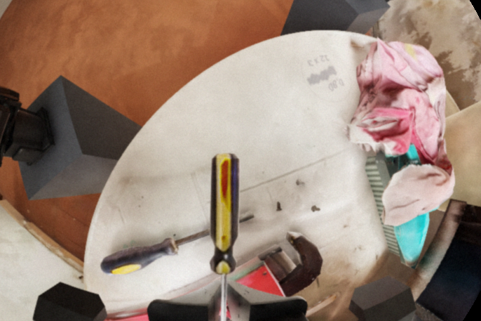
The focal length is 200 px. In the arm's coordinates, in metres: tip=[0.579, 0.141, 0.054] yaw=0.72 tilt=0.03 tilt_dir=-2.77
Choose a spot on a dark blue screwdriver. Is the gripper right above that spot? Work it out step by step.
Dark blue screwdriver: pixel (143, 253)
Going straight down, the gripper lands at: (224, 257)
Offset right in the picture ≈ -0.081 m
Offset up in the picture ≈ 0.007 m
Picture right, in the arm's axes = (cos(yaw), sin(yaw)) = (cos(0.72), sin(0.72)) = (0.752, 0.659)
Picture up, in the arm's axes = (-sin(yaw), cos(yaw)) = (-0.659, 0.752)
Move = offset right × picture right + offset up × picture up = -0.081 × (0.752, 0.659) + 0.007 × (-0.659, 0.752) = (-0.066, -0.048) m
Target = tip + move = (0.579, 0.141) + (-0.066, -0.048) = (0.513, 0.093) m
Distance to move = √((-0.066)² + (-0.048)²) = 0.082 m
Lined up (within 0.02 m)? 0.082 ≥ 0.02, so no
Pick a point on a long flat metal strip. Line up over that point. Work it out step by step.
Long flat metal strip: pixel (319, 304)
Going straight down, the gripper lands at: (224, 257)
Offset right in the picture ≈ 0.120 m
Offset up in the picture ≈ -0.079 m
Picture right, in the arm's axes = (cos(yaw), sin(yaw)) = (cos(0.72), sin(0.72)) = (0.752, 0.659)
Picture up, in the arm's axes = (-sin(yaw), cos(yaw)) = (-0.659, 0.752)
Move = offset right × picture right + offset up × picture up = 0.120 × (0.752, 0.659) + (-0.079) × (-0.659, 0.752) = (0.142, 0.020) m
Target = tip + move = (0.579, 0.141) + (0.142, 0.020) = (0.721, 0.161) m
Distance to move = √(0.142² + 0.020²) = 0.143 m
Lined up before the move (within 0.02 m)? 0.143 ≥ 0.02, so no
